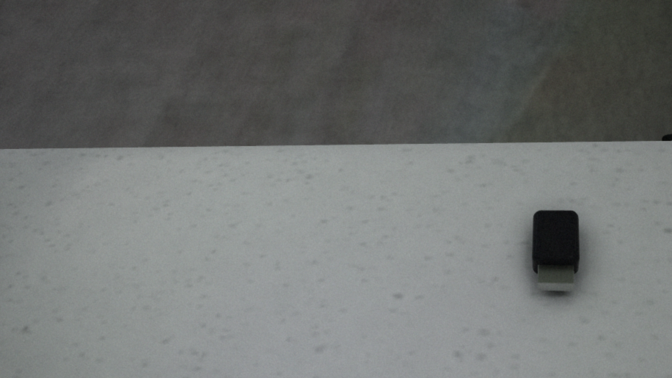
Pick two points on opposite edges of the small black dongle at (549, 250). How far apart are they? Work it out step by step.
True span: about 1.6 cm
Edges: (531, 250), (579, 250)
Apparent span = 579 - 531 = 48 px
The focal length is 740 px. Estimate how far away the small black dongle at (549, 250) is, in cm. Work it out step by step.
Depth = focal length * true span / apparent span = 740 * 1.6 / 48 = 24.7 cm
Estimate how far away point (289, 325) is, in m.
0.27
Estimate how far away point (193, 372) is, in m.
0.26
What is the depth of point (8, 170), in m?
0.36
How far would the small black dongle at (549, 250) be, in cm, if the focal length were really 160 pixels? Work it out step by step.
Depth = focal length * true span / apparent span = 160 * 1.6 / 48 = 5.3 cm
